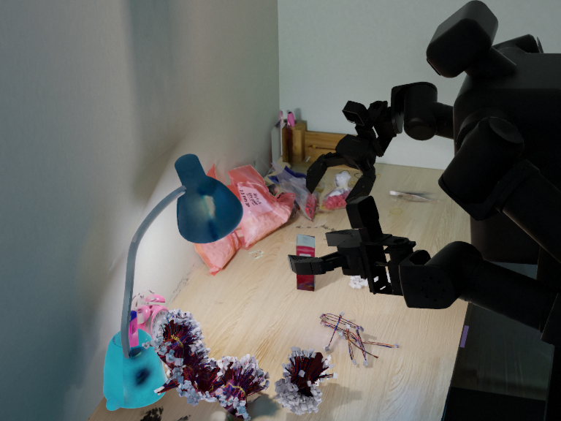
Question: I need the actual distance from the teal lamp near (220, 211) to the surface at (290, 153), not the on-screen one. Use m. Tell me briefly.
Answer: It comes to 0.95m.

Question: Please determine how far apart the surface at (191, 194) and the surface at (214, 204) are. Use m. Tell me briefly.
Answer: About 0.04m.

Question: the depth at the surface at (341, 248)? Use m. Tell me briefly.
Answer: It's 1.73m away.

